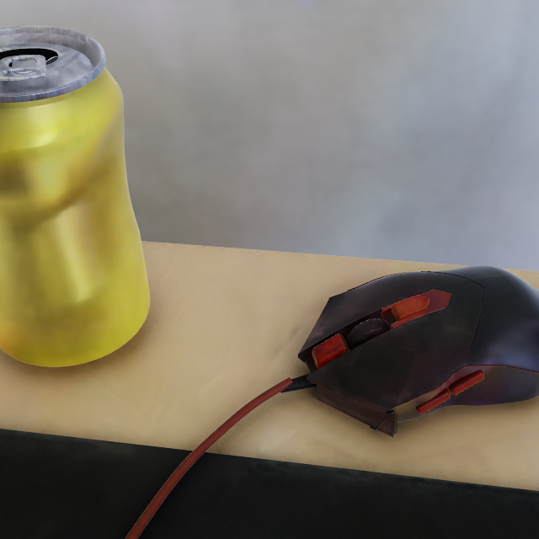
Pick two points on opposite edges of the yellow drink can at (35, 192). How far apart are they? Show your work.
Physical size ≈ 12.9 cm
Edge pixels: (13, 26), (59, 367)
Apparent size = √((59 − 13)² + (367 − 26)²) = 344 px
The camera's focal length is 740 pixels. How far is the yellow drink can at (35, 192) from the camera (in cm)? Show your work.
Depth = focal length × physical size ÷ apparent size = 740 × 12.9 ÷ 344 = 27.8 cm
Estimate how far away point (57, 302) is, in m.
0.276
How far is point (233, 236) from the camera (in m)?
0.780
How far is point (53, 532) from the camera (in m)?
0.244
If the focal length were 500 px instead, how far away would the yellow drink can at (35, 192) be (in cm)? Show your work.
Depth = focal length × physical size ÷ apparent size = 500 × 12.9 ÷ 344 = 18.8 cm
